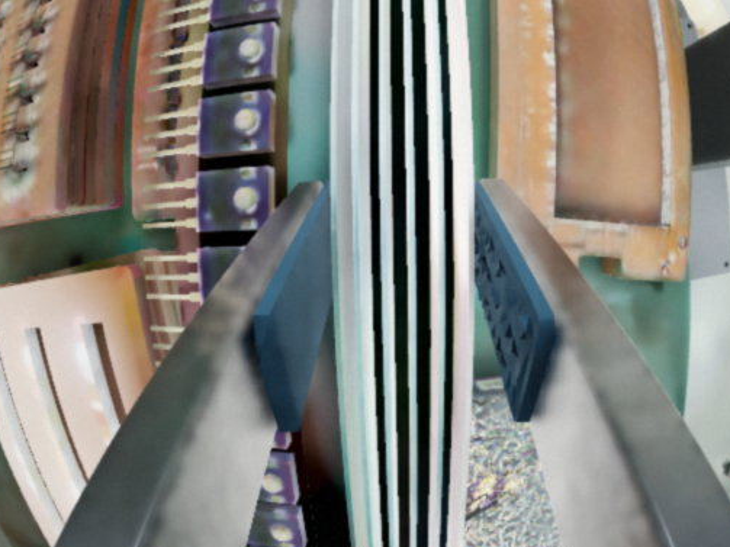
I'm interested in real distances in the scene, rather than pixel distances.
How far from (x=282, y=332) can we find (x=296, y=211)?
0.102ft

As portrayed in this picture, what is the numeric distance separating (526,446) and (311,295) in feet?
0.822

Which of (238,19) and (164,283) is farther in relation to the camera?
(164,283)

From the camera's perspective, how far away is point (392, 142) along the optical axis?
10.2 centimetres

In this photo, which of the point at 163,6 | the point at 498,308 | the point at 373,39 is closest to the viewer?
the point at 498,308

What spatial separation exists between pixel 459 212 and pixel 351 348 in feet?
0.136

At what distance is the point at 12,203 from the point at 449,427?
0.282m

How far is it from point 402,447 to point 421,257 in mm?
54

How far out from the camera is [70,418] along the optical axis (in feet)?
0.704

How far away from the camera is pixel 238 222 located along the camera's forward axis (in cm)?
10.3

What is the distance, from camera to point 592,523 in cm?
2.9

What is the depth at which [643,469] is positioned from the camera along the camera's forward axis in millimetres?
24

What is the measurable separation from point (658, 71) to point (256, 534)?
1.071 feet

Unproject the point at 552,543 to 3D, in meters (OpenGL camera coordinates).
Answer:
(0.143, -0.216, -0.258)

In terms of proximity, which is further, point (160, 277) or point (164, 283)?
point (164, 283)

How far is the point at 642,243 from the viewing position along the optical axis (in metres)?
0.210

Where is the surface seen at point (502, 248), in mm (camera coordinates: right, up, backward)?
(21, 4, -60)

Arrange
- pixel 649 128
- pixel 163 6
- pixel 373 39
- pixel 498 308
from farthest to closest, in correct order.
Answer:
pixel 163 6 → pixel 649 128 → pixel 373 39 → pixel 498 308

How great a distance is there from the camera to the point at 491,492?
0.244 metres

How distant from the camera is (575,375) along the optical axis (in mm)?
37

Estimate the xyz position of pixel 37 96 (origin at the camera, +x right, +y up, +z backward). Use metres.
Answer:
(-0.210, 0.109, -0.190)

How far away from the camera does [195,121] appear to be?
107 mm

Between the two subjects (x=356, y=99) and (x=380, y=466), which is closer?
(x=356, y=99)
